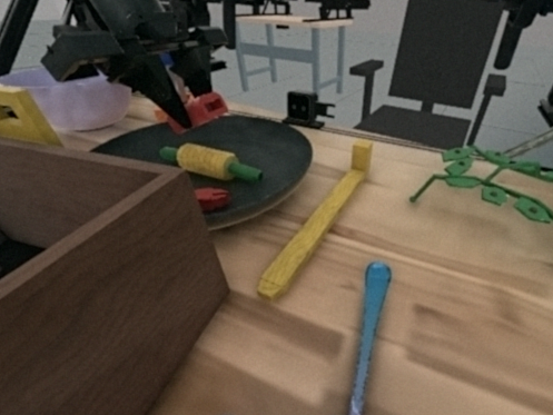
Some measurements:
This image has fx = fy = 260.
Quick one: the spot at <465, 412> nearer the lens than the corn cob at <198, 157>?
Yep
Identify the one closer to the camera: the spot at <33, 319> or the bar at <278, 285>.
The spot at <33, 319>
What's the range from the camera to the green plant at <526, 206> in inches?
7.3 in
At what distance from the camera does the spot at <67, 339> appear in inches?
4.5 in
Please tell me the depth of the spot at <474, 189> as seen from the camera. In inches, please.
10.8 in
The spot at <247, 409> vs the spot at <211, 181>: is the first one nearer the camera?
Yep
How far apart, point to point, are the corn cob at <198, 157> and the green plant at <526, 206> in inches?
13.2 in
